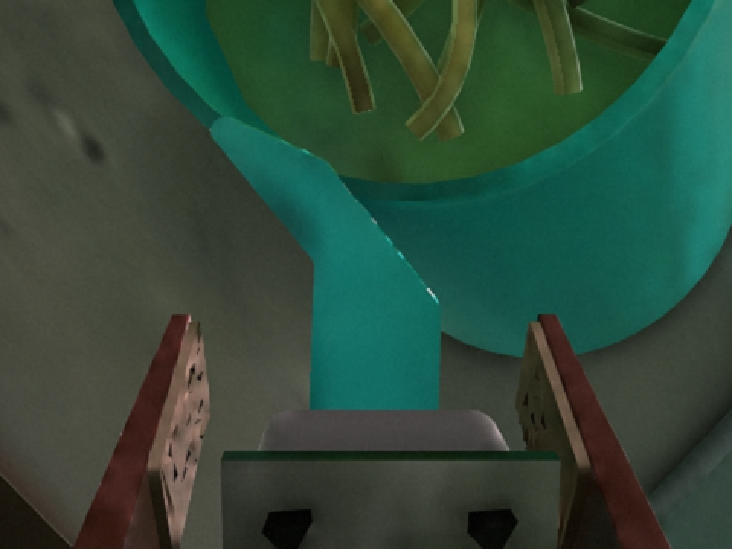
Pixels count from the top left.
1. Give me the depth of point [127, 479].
11.6 cm.
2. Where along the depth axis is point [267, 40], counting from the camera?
18.9 cm.
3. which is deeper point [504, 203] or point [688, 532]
Point [688, 532].
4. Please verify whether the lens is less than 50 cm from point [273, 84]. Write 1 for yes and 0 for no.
1
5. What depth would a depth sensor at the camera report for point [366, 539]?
6.3 cm.
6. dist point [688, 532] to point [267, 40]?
24.7 cm.
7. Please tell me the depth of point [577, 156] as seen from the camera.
17.5 cm.
